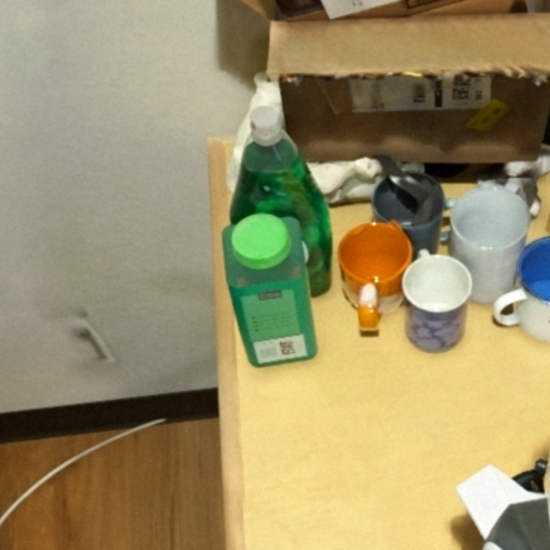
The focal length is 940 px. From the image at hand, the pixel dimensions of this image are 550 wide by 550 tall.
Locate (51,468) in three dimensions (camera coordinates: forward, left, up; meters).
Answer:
(1.946, 0.452, -0.397)

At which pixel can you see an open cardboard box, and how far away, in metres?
[395,56], 0.921 metres

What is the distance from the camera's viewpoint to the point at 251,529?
99.5 centimetres

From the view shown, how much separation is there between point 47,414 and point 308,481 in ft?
3.385

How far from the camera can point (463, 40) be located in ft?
3.041

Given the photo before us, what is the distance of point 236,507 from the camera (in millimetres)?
1013

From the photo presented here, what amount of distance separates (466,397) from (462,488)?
13.27 inches

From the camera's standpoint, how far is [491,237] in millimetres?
1145

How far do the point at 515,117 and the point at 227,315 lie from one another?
41.4 centimetres

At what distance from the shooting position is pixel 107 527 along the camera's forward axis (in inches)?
72.88

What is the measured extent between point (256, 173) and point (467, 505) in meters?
0.426

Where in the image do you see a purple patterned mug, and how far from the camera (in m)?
(429, 292), 1.116 m

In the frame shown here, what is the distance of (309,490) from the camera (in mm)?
1014

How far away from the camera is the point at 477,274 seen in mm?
1074

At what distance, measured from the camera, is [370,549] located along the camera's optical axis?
964 millimetres

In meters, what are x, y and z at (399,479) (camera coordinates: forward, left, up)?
(1.007, -0.136, -0.225)
